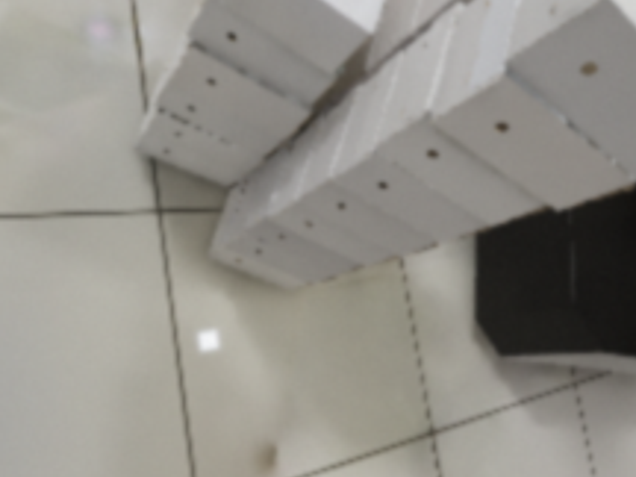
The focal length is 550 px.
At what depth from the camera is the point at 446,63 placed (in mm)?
409

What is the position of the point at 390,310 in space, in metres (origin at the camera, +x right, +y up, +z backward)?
(0.132, -0.124, -0.933)

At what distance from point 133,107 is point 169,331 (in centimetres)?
31.4

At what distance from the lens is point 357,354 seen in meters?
0.885

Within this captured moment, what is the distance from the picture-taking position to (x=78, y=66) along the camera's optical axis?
0.777 m

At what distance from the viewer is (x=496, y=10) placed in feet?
1.227

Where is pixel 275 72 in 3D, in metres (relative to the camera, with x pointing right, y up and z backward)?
(-0.036, 0.163, -0.559)

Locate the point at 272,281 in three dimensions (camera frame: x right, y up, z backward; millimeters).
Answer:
(-59, -65, -833)

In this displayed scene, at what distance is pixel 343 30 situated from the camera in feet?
1.566

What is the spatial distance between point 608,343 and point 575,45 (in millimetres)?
656

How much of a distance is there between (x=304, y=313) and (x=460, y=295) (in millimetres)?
330

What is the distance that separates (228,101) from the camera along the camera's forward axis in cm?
61.0

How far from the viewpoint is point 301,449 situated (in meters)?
0.808

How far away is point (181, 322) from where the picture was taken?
76.7 centimetres

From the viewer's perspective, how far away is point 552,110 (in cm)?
34.6
